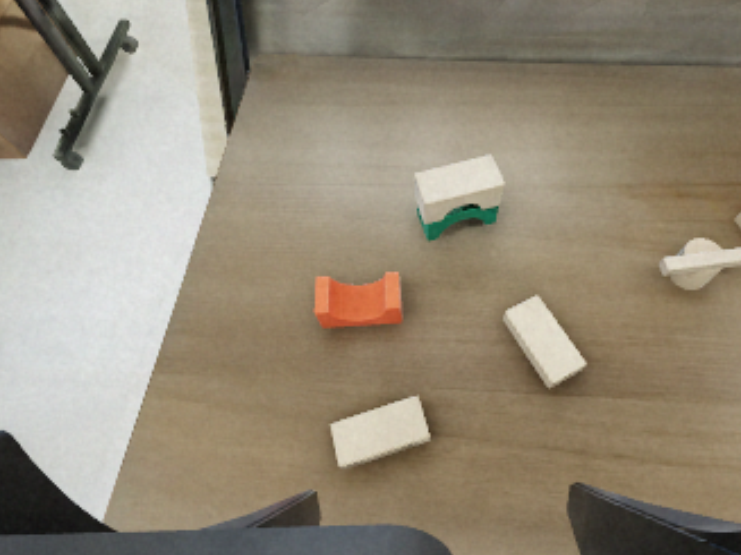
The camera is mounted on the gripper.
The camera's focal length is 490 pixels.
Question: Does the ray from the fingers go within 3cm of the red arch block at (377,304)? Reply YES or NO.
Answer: NO

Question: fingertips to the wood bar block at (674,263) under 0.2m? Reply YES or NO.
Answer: NO

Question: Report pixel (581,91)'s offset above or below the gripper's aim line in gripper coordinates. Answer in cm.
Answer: The gripper's vertical error to pixel (581,91), expressed in its own frame, is 7cm up.

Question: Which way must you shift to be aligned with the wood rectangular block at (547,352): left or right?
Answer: From what I can see, right.

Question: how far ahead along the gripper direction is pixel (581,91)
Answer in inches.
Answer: About 16in.

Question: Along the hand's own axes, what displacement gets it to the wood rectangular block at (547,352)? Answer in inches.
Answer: The hand-frame displacement from the fingertips to the wood rectangular block at (547,352) is 3in right, 3in down and 7in forward.

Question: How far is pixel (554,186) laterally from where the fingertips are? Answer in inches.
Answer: Should be 4in right.

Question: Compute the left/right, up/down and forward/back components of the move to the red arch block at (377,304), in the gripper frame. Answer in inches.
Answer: It's 2in left, 2in down and 8in forward in the gripper's frame.

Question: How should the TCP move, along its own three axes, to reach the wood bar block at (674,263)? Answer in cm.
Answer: In the end effector's frame, the offset from the fingertips to the wood bar block at (674,263) is 17cm right, 2cm down and 21cm forward.

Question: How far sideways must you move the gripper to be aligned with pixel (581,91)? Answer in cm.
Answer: From here, 15cm right.

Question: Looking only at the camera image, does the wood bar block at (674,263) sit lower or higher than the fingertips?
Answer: The wood bar block at (674,263) is higher in the camera image.

